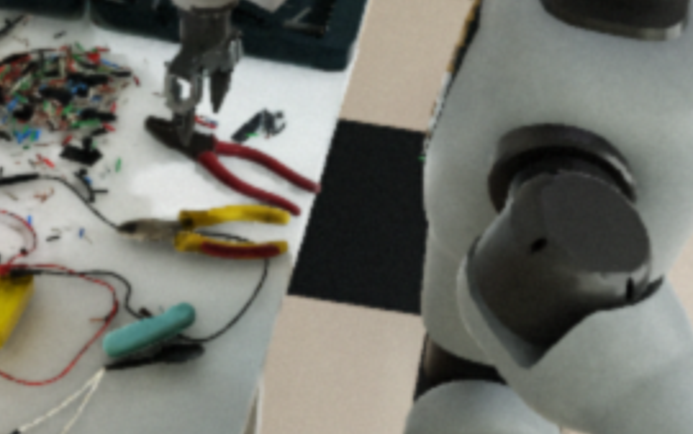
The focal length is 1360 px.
From the camera's viewpoint, the farther of point (57, 273) and point (363, 68) is point (363, 68).
The camera is separated from point (481, 16) by 1.01 m.
Looking through the camera, the red handled pliers at (162, 134) is about 1.49 m away.
From the camera, point (204, 430) is more distant than point (673, 327) by 0.42 m.
Measured from the camera, point (26, 163) is 1.46 m away.
The range from the camera to point (50, 39) is 1.59 m.
